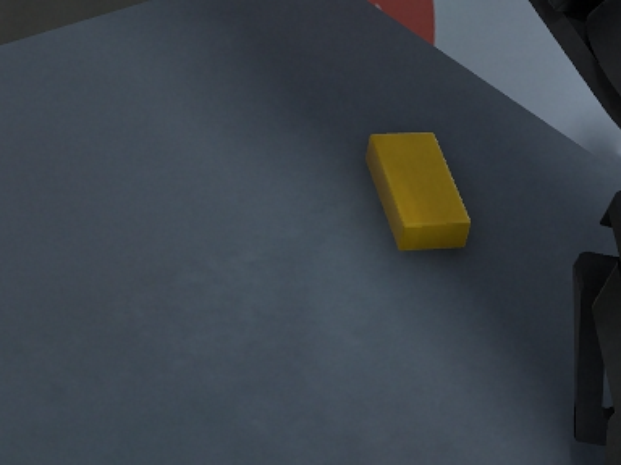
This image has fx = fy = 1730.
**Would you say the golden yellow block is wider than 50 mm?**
No.

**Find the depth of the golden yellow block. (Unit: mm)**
About 756 mm.

